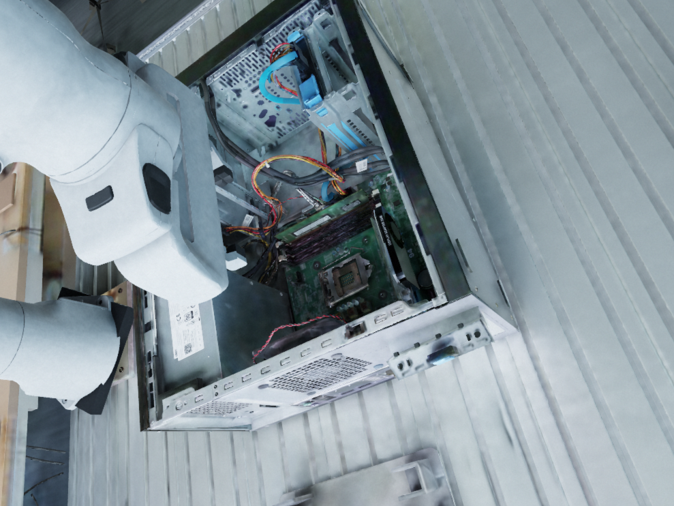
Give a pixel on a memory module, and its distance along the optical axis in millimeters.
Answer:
(302, 226), 640 millimeters

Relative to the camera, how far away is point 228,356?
1.672 feet

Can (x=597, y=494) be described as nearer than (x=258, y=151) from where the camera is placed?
Yes

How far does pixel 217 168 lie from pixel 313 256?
21.4 cm

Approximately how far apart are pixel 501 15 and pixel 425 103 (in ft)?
0.49

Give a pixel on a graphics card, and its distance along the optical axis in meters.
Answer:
[398, 266], 0.503 meters

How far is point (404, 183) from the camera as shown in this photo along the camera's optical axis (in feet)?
1.41

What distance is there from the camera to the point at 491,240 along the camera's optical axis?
570 mm

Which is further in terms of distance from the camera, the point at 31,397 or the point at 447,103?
the point at 31,397

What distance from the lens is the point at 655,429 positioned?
431 millimetres

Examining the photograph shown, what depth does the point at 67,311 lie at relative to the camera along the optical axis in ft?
2.46

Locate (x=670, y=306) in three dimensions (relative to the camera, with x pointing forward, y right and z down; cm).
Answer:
(45.2, 30.3, 4.8)

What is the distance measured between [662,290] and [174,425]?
499 mm

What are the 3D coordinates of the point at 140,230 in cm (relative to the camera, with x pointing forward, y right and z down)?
(30.2, -11.9, -1.4)

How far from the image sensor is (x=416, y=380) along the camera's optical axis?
55.3 centimetres

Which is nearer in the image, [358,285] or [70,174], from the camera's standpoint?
[70,174]

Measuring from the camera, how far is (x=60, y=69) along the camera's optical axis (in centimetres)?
26.6

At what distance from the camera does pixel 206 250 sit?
1.198 feet

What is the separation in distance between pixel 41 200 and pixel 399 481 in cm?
122.4
